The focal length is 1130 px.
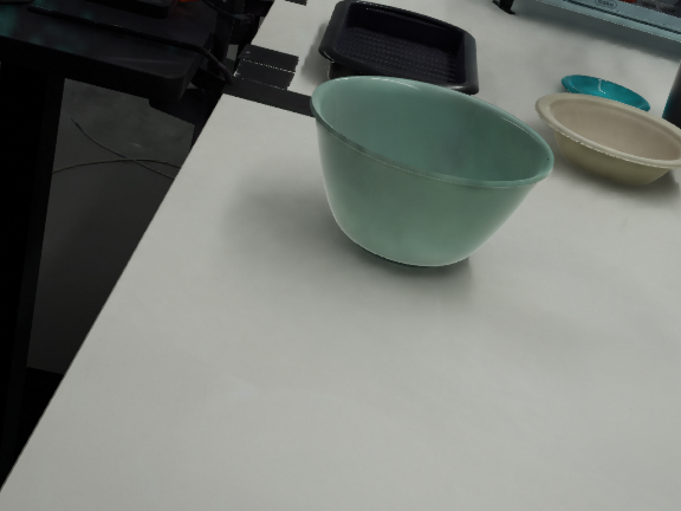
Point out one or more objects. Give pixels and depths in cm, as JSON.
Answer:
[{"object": "beige bowl", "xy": [603, 125], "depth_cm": 107.7}, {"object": "mint green bowl", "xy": [442, 189], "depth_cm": 68.3}]

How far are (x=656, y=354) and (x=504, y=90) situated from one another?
49.6 centimetres

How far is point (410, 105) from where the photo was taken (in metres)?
0.818

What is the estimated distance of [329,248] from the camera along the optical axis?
29.56 inches

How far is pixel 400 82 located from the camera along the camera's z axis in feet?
2.673

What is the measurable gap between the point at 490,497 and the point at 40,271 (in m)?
1.693

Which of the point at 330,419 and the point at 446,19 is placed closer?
the point at 330,419

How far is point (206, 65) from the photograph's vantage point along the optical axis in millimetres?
1088

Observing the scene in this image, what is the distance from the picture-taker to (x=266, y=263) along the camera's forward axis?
713 millimetres

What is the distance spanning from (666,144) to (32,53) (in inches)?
22.48

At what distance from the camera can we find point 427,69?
45.31 inches

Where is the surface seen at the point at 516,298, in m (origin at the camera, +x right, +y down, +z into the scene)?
(0.117, 0.029, 0.751)

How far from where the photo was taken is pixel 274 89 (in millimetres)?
999

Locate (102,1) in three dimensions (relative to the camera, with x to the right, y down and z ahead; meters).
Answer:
(-0.217, -0.232, 1.039)

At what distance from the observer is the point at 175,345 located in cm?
60.8

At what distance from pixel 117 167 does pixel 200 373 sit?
2066mm

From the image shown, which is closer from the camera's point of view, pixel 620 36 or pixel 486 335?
pixel 486 335

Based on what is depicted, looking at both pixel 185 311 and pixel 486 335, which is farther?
pixel 486 335
